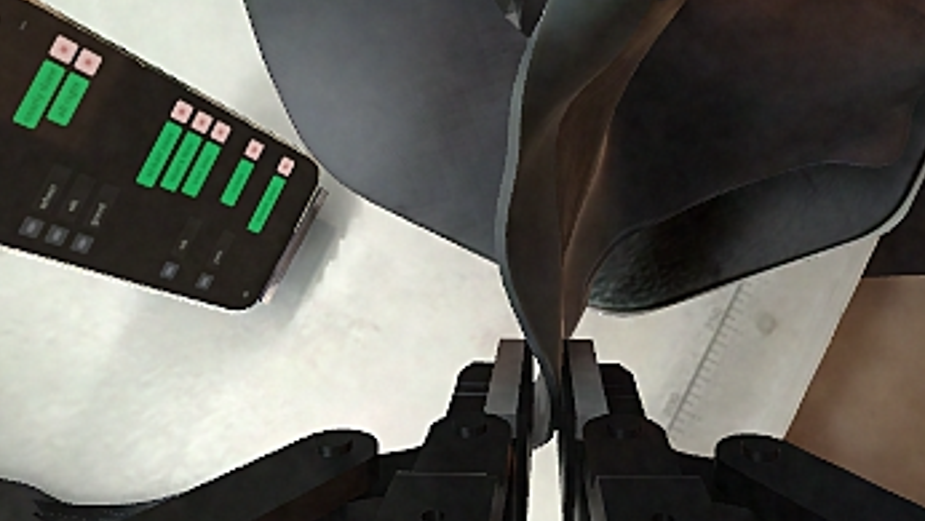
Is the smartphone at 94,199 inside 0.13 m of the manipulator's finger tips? No.
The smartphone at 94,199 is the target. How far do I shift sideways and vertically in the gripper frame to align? 0.166 m left / 0.013 m up.
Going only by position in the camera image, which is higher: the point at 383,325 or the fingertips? The point at 383,325.
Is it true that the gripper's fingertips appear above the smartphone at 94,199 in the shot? No.
